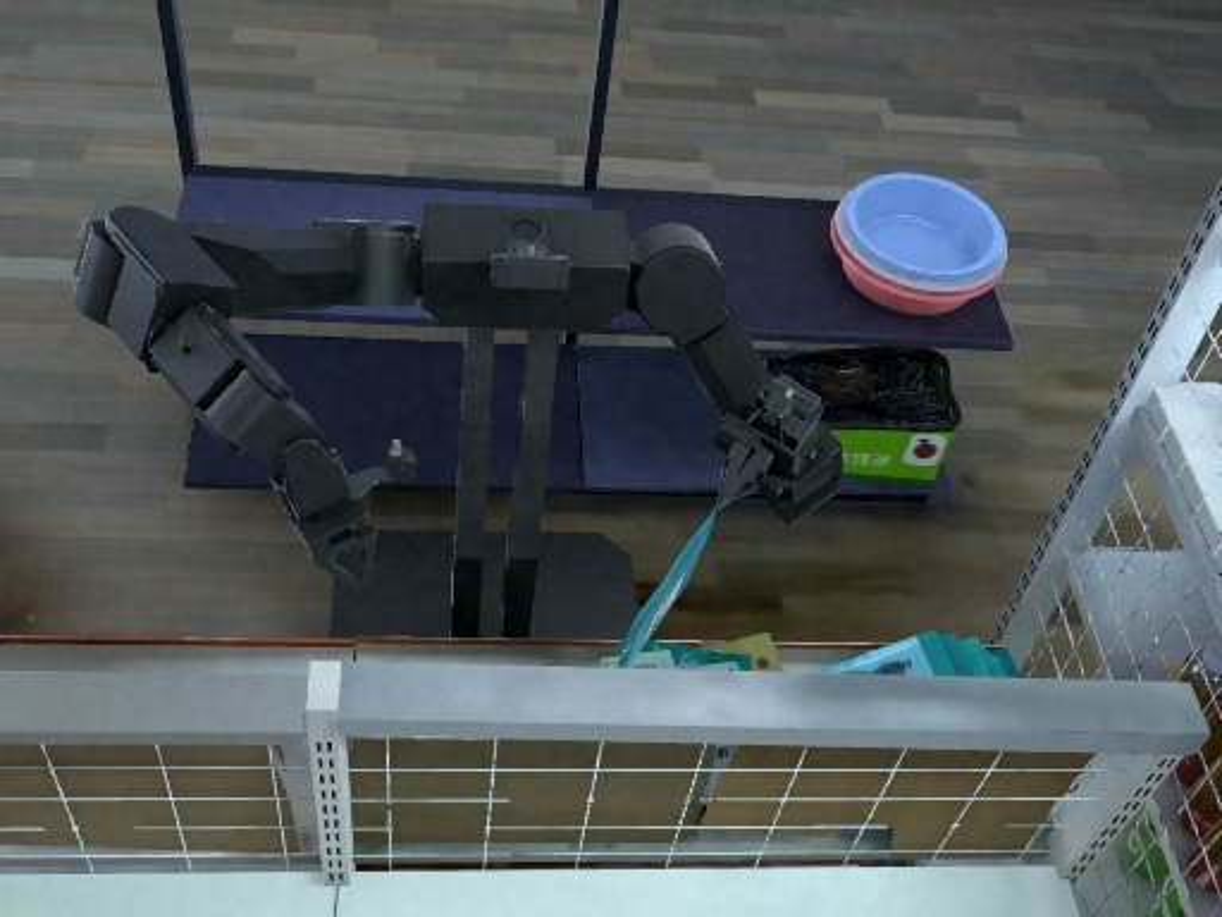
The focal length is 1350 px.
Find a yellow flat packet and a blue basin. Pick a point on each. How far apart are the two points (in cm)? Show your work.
Yellow flat packet: pixel (764, 662), depth ≈ 179.7 cm
Blue basin: pixel (915, 228), depth ≈ 303.9 cm
Difference across the image ≈ 92.6 cm
Depth difference = 303.9 - 179.7 = 124.2 cm
Straight-line distance = sqrt(difference across the image^2 + depth difference^2) = sqrt(92.6^2 + 124.2^2) = 154.9 cm
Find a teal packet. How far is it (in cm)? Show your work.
Position in the image: (643, 624)
Edges: (618, 662), (708, 533)
Size in pixels = sqrt((708 - 618)^2 + (662 - 533)^2) = 157 px
Physical size ≈ 18.5 cm
Distance from the camera = focal length * physical size / size in pixels = 1350 * 18.5 / 157 = 159.1 cm
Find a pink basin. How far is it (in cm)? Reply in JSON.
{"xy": [860, 275], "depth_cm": 284.9}
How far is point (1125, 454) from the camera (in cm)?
174.3
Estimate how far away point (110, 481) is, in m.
3.10
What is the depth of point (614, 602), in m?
2.72
